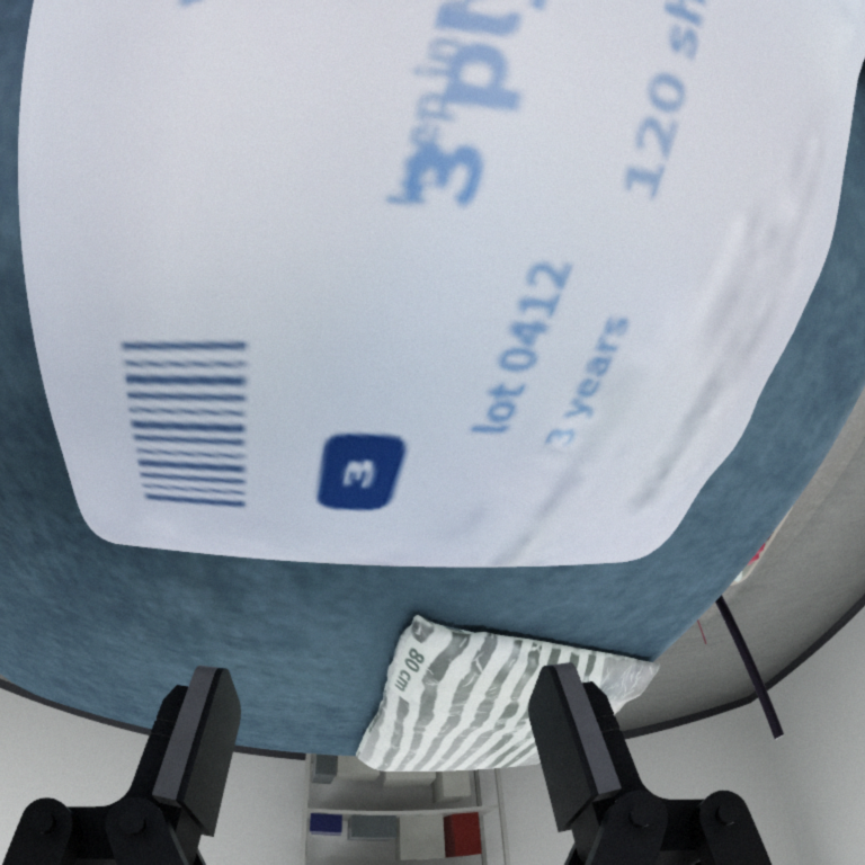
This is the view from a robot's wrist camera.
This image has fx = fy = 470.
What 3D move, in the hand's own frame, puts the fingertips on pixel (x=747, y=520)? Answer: right by 22.0 cm, then down by 3.5 cm, then forward by 10.7 cm
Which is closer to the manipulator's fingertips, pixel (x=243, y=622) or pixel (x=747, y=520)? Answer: pixel (x=243, y=622)
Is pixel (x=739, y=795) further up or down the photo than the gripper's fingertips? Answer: down
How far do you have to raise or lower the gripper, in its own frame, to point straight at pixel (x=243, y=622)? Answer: down by 11.0 cm
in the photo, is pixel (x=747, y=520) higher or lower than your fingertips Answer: higher
